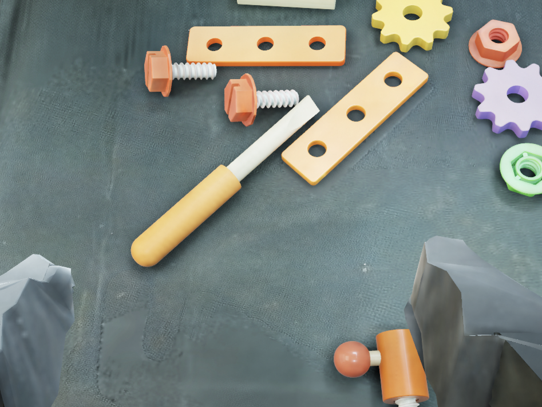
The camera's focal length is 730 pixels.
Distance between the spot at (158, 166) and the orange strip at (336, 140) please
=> Roughly 4.6 inches.
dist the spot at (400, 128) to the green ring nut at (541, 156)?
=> Roughly 3.4 inches.
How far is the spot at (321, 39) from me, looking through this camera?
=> Roughly 19.9 inches.
